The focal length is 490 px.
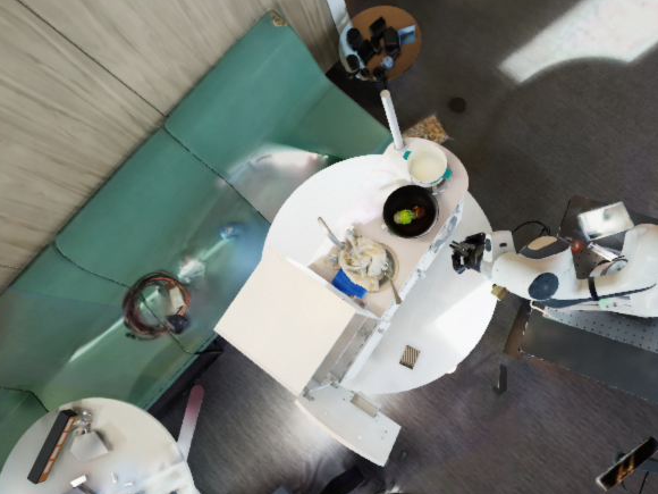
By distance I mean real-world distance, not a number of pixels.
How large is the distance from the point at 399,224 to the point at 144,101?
1.348 metres

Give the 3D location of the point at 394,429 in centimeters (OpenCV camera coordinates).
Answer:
(19.6, 54.7, 147.2)

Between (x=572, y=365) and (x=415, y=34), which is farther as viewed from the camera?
(x=415, y=34)

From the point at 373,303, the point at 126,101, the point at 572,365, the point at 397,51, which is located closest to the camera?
the point at 373,303

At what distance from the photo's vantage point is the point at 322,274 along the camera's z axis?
1622 mm

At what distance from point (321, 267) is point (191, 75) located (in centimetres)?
124.3

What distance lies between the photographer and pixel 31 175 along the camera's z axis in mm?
2040

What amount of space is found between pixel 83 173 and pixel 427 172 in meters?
1.572

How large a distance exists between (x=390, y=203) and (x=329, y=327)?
523 mm

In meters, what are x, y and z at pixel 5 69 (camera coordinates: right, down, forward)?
(-1.089, -0.595, 1.663)

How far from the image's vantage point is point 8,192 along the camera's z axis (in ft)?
6.626

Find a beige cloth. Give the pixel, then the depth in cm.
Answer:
[360,260], 154.2 cm

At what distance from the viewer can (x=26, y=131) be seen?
1.882 metres

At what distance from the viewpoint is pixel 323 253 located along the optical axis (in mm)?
1634

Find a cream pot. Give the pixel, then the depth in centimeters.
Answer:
(429,174), 157.2 centimeters

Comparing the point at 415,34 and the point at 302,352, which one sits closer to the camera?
the point at 302,352

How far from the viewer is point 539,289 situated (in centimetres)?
107.3

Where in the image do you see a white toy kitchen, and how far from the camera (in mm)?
(303, 333), 1216 mm

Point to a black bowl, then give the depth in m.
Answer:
(416, 195), 1.555 m

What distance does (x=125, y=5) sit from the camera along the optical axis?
180.5cm

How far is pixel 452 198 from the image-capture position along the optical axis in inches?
61.89
